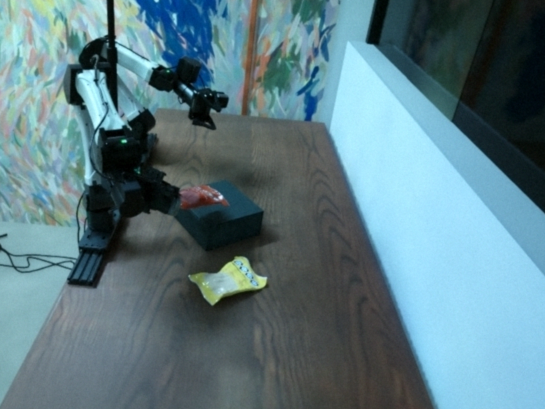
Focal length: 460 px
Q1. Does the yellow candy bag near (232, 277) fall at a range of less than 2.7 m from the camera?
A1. Yes

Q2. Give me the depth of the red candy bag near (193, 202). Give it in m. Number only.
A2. 1.13

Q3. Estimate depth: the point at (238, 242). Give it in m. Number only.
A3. 1.30

